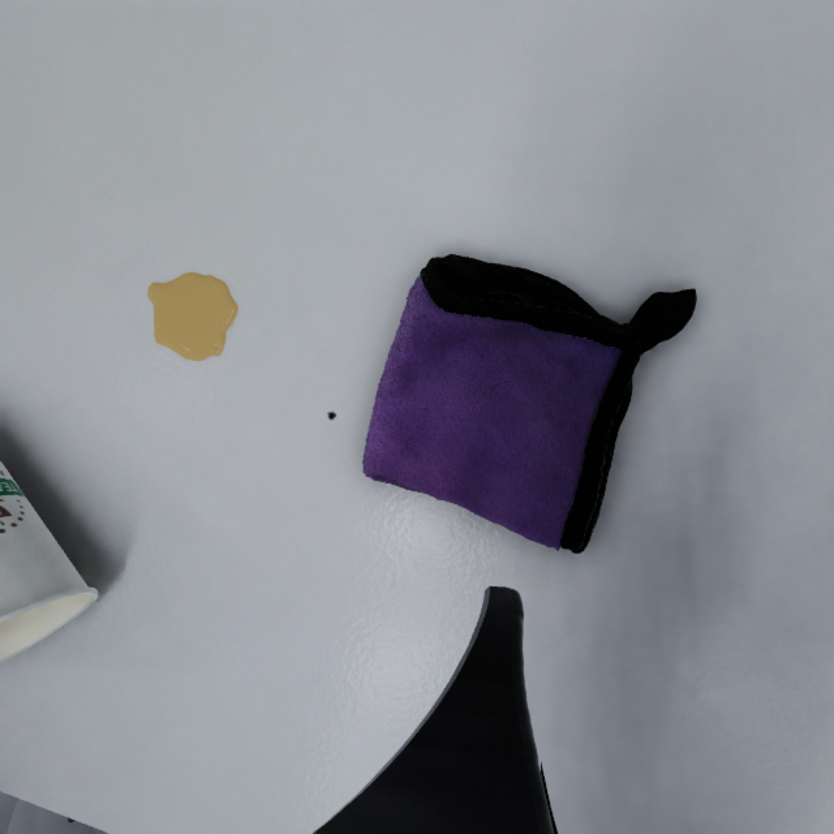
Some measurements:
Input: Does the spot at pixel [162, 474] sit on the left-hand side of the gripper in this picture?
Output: yes
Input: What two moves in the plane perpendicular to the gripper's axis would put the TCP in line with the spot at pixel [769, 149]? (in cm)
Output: Move 9.6 cm right and 11.3 cm up.
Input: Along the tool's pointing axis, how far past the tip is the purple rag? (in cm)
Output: 16.1 cm from the fingertips.
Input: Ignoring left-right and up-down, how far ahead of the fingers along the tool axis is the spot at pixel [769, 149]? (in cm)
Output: Still 20.9 cm.
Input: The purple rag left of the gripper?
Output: yes
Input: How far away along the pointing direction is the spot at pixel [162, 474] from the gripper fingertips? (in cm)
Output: I'd say 16.6 cm.
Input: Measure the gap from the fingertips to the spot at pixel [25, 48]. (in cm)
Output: 39.3 cm from the fingertips.
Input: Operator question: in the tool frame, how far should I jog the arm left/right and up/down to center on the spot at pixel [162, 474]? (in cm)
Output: You'd move 19.5 cm left and 4.2 cm down.
